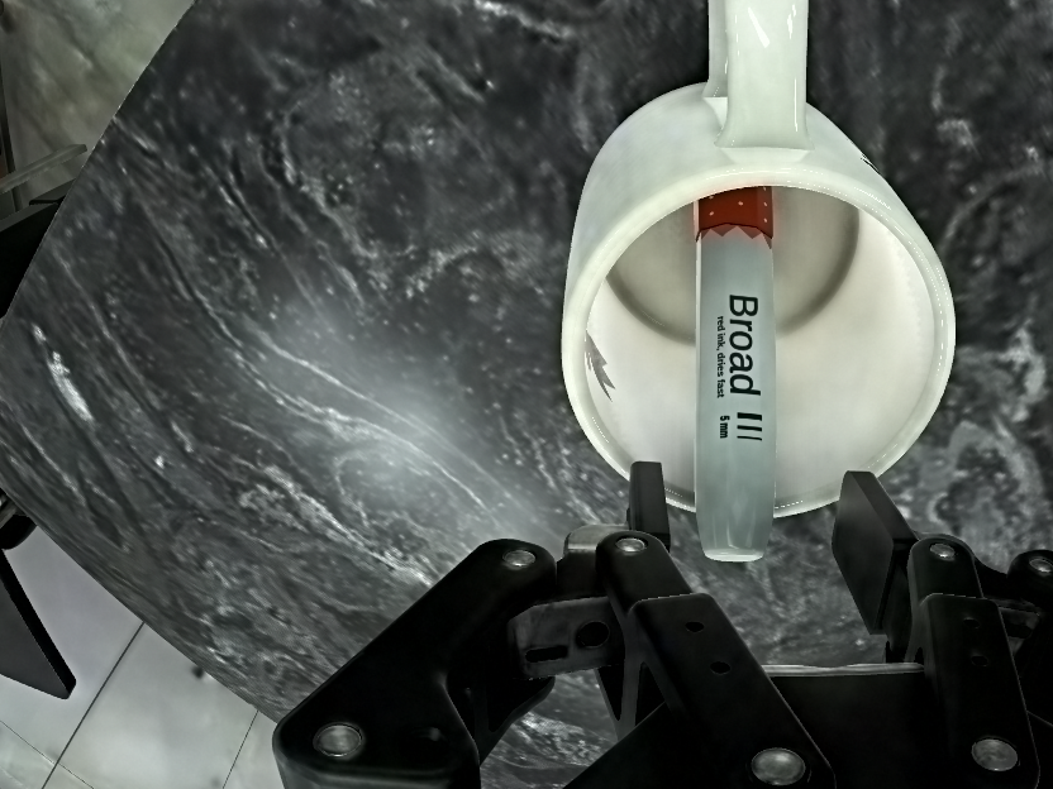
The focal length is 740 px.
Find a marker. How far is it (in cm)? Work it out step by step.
Location: (723, 304)
Endpoints: (695, 392), (776, 392)
Apparent size = 776 − 695 = 81 px
Real size ≈ 2.0 cm
Distance from the camera = focal length × real size / apparent size = 740 × 2.0 / 81 = 18.3 cm
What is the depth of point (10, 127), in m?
1.173
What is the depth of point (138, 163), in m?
0.246
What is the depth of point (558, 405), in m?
0.289
